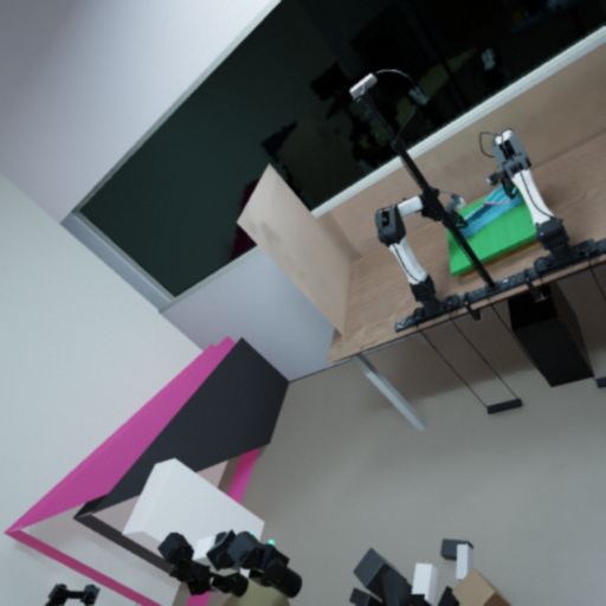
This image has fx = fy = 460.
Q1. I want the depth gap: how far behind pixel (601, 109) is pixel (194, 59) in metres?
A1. 0.34

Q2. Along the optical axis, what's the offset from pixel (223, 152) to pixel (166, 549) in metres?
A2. -1.17

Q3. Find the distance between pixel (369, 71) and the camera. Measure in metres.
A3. 2.15

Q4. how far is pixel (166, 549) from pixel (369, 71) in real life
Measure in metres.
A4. 2.13

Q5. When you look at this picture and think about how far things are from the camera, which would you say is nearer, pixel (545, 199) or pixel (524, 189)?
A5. pixel (524, 189)

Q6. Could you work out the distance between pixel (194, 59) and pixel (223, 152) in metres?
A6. 0.49

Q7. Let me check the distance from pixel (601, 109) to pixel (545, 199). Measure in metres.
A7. 0.45

